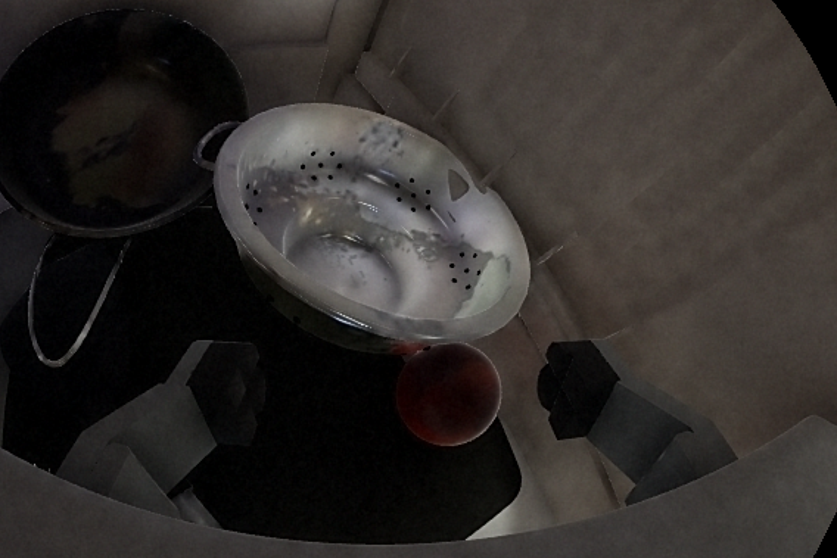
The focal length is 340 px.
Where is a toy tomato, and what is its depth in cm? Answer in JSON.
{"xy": [438, 404], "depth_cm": 10.2}
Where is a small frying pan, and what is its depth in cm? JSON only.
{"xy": [115, 77], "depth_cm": 8.0}
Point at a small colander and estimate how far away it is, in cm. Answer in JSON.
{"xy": [358, 205], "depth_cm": 13.7}
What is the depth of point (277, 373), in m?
0.122
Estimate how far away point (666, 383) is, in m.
0.084
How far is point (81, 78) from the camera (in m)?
0.070
